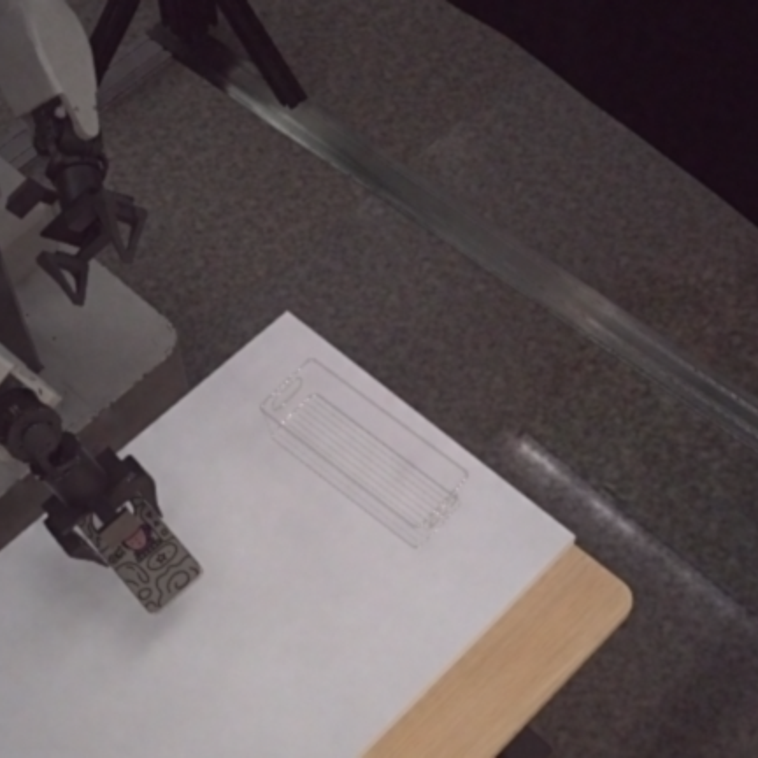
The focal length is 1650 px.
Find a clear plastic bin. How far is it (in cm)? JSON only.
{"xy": [323, 427], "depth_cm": 208.7}
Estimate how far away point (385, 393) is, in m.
2.11
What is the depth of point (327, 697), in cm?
189.7
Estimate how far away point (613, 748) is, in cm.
244.6
